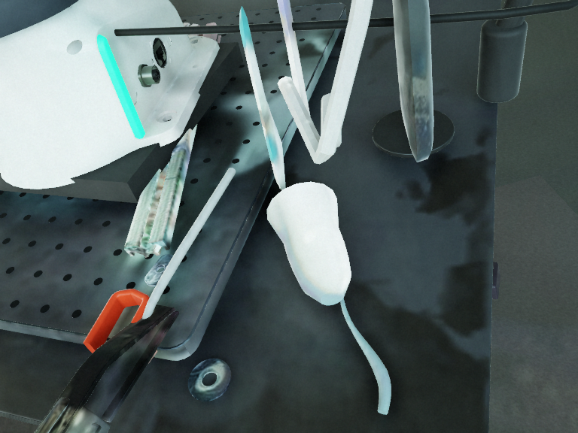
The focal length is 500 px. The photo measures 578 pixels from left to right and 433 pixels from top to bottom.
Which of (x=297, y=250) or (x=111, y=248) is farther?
(x=111, y=248)

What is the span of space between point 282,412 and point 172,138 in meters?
0.21

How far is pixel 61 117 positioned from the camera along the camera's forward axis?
339 millimetres

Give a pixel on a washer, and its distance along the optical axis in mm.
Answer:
(216, 366), 285 mm

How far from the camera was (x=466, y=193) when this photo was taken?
344 millimetres

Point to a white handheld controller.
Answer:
(325, 266)

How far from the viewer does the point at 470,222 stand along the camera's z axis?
1.066 ft

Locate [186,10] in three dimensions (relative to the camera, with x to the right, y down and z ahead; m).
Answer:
(-0.144, -0.289, 0.701)

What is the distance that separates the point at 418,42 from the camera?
0.763ft

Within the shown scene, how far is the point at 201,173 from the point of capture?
1.258ft

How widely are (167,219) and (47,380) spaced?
0.399 feet

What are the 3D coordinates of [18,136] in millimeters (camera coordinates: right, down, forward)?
(-186, -55, 344)

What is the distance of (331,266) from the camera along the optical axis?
27.9cm

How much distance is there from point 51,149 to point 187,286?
14.4cm

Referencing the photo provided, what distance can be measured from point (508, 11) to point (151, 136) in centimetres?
24.5

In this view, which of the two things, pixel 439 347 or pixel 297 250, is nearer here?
pixel 439 347

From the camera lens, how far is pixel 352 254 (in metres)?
0.33

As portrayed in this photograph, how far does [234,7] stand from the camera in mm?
671

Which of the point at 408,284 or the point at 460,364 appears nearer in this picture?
the point at 460,364
